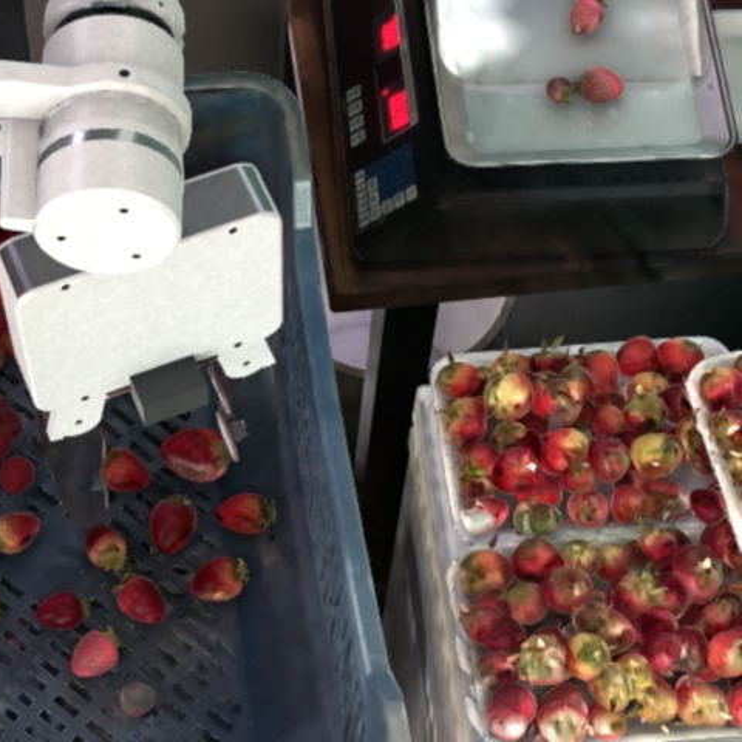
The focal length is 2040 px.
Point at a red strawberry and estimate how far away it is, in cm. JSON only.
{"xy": [138, 605], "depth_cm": 141.8}
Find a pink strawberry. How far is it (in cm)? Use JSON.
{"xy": [91, 660], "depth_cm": 139.4}
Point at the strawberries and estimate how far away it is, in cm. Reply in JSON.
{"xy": [626, 654], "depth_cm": 132.1}
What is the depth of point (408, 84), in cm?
172.9
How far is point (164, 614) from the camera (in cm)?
142.9
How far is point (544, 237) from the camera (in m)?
1.71
